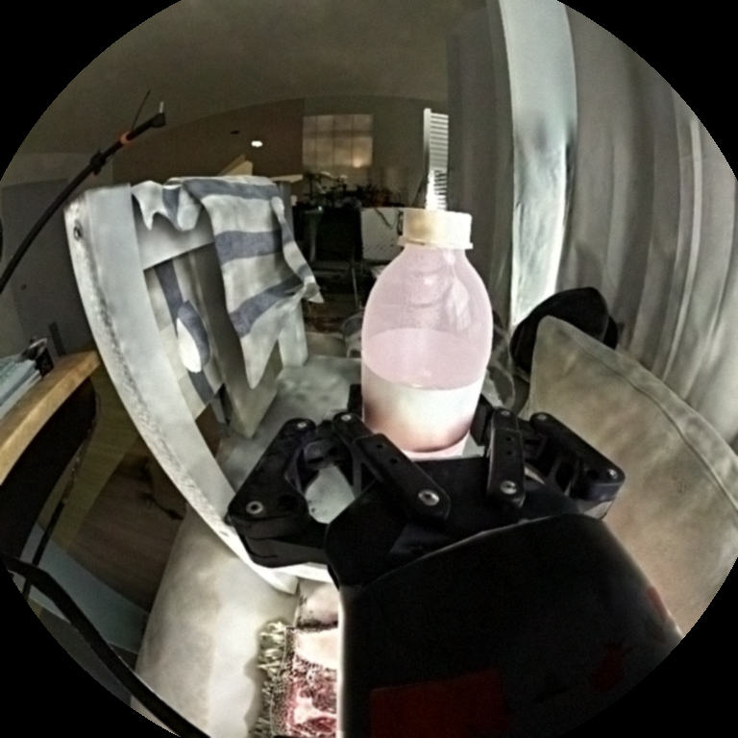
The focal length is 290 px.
Input: Which sits in front relative to the camera, the grey striped towel at (260, 277) or the spot at pixel (563, 339)?
Output: The grey striped towel at (260, 277).
Input: Is the spot at pixel (391, 474) nearer to the camera than the spot at pixel (101, 550), or the other way round?
Output: The spot at pixel (391, 474).
Input: Depth of the spot at pixel (356, 413) minus depth of the spot at pixel (297, 432)?
Output: 2.1 centimeters.
Input: How far does the spot at pixel (282, 590) lie from the point of view of this shot?
Output: 34.6 centimeters.
Input: How much distance lies between the grey striped towel at (260, 277) and the spot at pixel (101, 550), point to point?
Output: 131.2 centimeters.
Input: What's the distance to the spot at pixel (687, 411) from the camera position?
Output: 18.1 centimeters.
